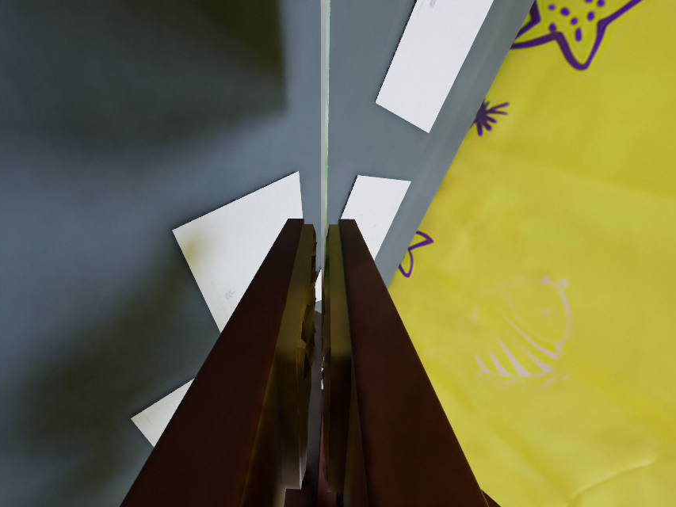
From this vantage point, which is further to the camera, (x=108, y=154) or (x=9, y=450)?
(x=9, y=450)

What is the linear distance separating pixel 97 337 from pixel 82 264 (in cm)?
5.3

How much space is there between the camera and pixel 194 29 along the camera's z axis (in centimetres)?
12.5

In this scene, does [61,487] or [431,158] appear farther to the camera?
[431,158]

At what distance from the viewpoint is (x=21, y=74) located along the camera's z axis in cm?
9.5

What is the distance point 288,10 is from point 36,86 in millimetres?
114

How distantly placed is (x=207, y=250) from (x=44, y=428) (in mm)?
146

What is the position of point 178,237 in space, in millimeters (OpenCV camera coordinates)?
(-92, -9, 168)

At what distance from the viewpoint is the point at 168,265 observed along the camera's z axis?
0.175 m

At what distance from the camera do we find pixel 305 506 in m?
0.107

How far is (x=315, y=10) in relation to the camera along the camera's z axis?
0.526 ft

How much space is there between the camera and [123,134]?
0.125 m

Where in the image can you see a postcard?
(323, 18)

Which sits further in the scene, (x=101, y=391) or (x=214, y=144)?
(x=101, y=391)

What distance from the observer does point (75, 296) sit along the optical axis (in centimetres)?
14.5

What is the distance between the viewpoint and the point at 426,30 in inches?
8.98

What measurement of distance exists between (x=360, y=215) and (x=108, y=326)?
218mm

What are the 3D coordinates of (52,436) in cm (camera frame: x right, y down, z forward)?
(-18.2, 11.6, 17.8)
